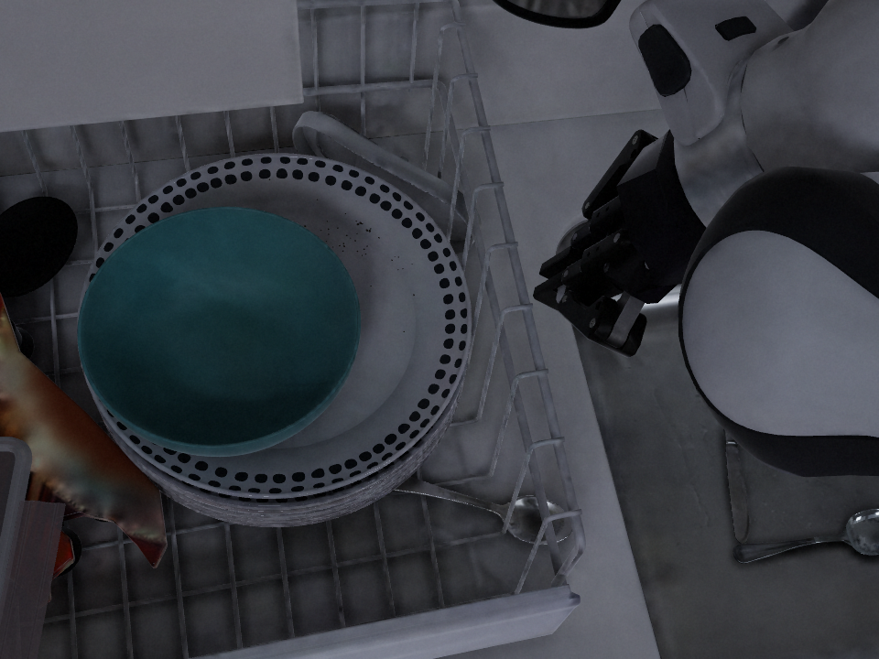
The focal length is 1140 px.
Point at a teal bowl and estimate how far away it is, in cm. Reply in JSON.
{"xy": [257, 346], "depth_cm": 78.7}
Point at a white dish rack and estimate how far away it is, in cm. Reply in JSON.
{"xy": [536, 621], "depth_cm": 72.0}
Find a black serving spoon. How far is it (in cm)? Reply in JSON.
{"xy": [22, 228], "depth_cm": 86.0}
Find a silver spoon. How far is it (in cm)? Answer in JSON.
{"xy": [869, 536], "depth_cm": 102.7}
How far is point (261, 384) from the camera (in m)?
0.77
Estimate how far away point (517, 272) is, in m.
0.72
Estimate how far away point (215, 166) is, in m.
0.83
